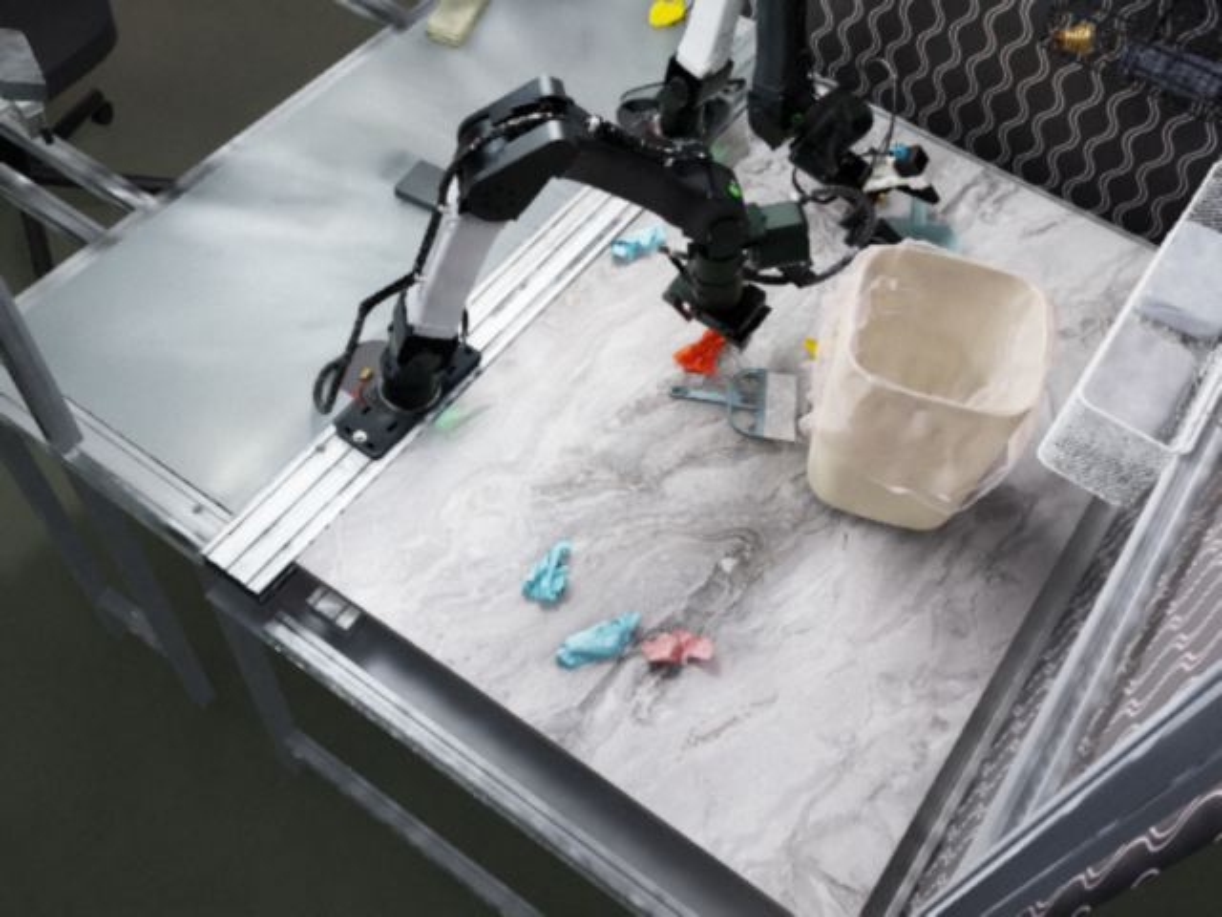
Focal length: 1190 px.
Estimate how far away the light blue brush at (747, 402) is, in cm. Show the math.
Real size ≈ 15.0 cm
Endpoints: (676, 399), (795, 405)
Size in the image = √((795 − 676)² + (405 − 399)²) = 119 px
Distance from the camera = focal length × real size / size in the image = 1190 × 15.0 / 119 = 150.0 cm
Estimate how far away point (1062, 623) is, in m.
1.36
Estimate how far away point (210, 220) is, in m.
1.58
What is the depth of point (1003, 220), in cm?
170.5
